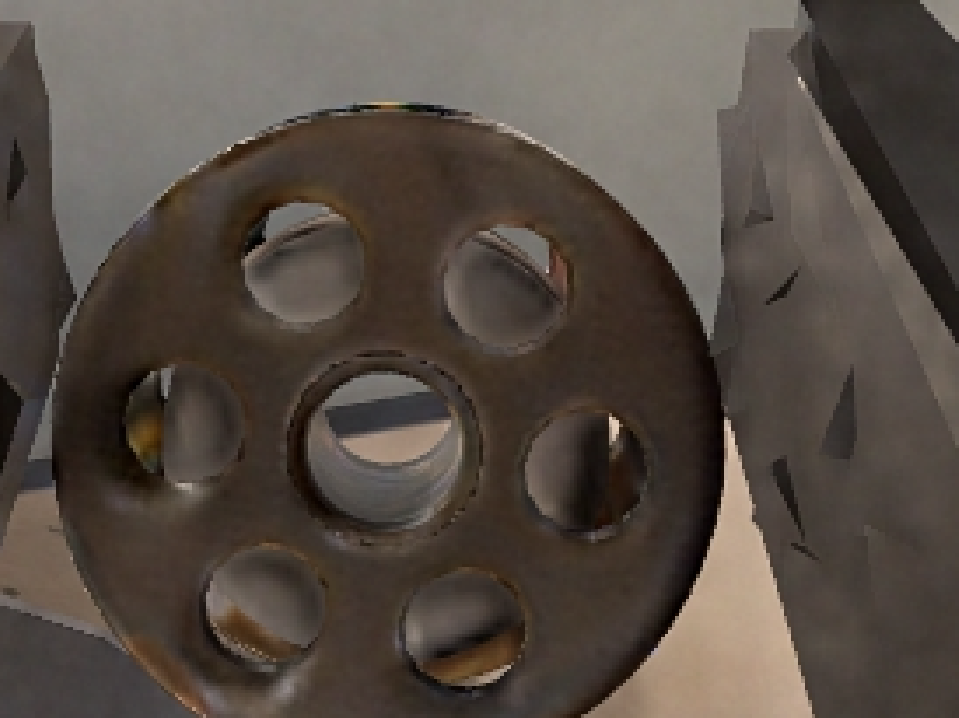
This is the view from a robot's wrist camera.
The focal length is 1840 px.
For the metal bobbin, the width is 1 inch.
